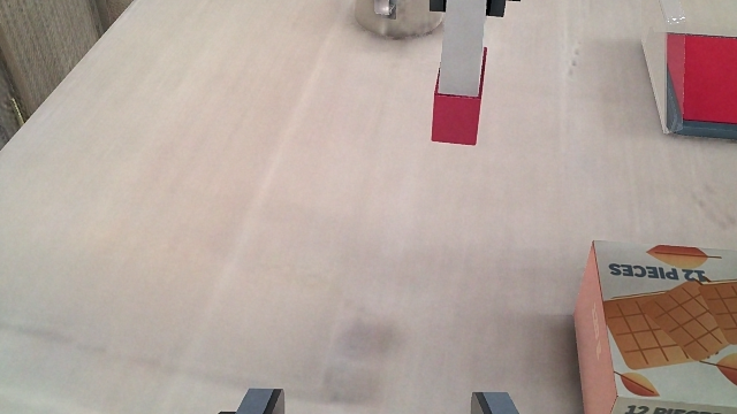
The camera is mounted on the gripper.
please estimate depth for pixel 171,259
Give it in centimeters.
41.3 centimeters
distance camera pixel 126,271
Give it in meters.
0.406 meters
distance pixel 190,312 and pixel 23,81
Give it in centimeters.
77.2 centimeters
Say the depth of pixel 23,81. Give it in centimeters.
101.8 centimeters
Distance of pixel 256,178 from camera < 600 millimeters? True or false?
true
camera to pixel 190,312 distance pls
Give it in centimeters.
38.5 centimeters
